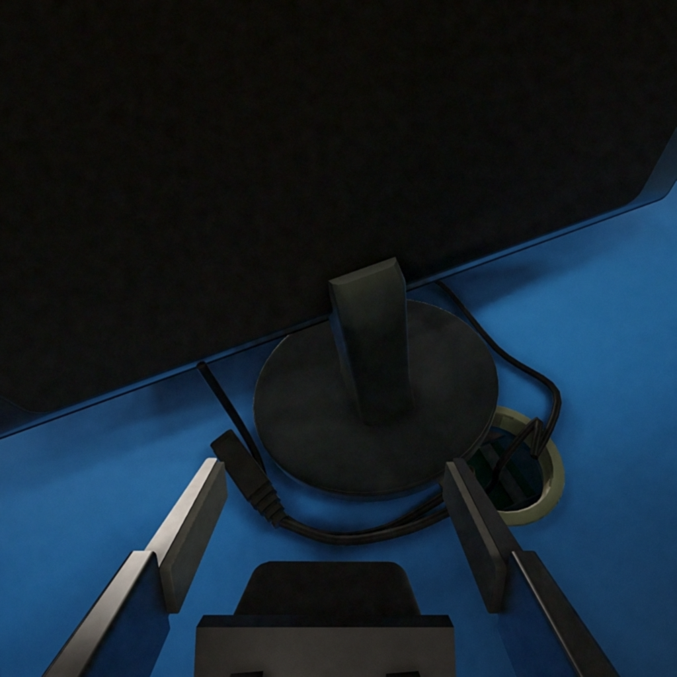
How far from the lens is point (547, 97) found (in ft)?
0.410

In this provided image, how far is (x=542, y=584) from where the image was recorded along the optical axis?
0.086 m

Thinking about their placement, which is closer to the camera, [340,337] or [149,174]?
[149,174]

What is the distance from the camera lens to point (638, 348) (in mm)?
237

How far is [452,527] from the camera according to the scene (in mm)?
186

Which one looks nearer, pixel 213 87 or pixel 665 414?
pixel 213 87

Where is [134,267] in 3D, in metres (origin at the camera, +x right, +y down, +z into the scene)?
(-0.068, -0.024, 0.119)

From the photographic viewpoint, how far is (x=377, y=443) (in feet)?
0.687

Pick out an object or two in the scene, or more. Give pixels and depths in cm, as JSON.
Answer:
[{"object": "cable connector", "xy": [244, 465], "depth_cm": 20.6}]

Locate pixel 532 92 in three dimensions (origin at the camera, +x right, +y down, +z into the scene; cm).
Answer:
(6.7, -8.5, 12.2)

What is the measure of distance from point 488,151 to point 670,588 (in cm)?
20.3

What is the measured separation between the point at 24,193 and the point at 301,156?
7.6 cm

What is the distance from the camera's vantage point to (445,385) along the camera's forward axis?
0.228 meters

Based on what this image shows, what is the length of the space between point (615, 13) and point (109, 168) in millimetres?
162

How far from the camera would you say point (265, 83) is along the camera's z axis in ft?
0.311

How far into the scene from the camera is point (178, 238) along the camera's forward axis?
117 millimetres

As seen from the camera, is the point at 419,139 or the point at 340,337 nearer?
the point at 419,139

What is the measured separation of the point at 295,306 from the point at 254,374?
0.139 m
